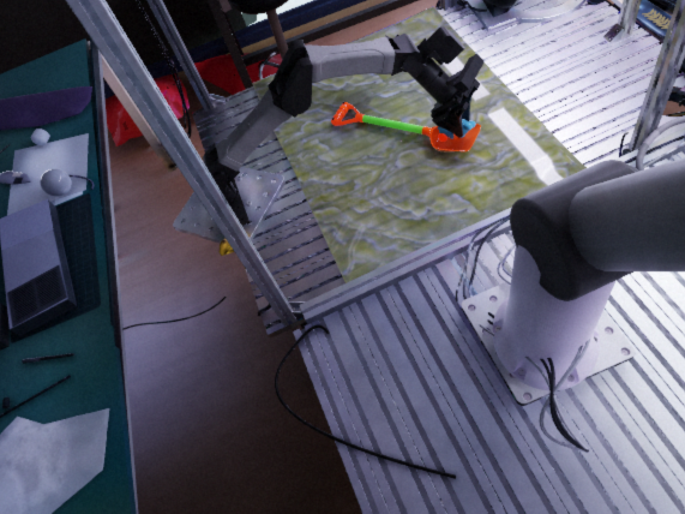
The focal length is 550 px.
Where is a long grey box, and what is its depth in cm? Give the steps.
Location: (44, 281)
Edge pixels: (5, 289), (70, 275)
Apparent size = √((70 - 5)² + (289 - 275)²) = 66 px
Actual size ≈ 15.9 cm
Distance = focal length × actual size / apparent size = 550 × 15.9 / 66 = 132.5 cm
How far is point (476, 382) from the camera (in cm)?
98.2
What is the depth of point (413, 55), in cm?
114.4
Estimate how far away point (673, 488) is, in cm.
82.5
